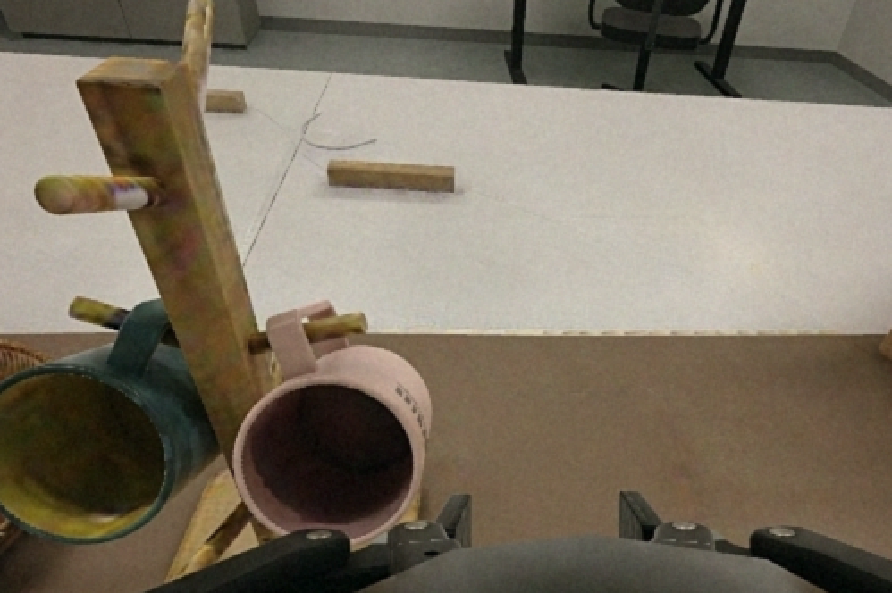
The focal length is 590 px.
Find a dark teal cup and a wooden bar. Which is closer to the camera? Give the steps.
Dark teal cup: pixel (104, 463), depth ≈ 30.9 cm
Wooden bar: pixel (356, 172), depth ≈ 82.7 cm
Compare the depths: 30.9 < 82.7
Closer to the camera: dark teal cup
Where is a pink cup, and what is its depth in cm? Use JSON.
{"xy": [297, 477], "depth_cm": 30.7}
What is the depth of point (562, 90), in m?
1.222
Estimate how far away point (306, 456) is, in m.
0.331
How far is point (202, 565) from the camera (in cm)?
25.8
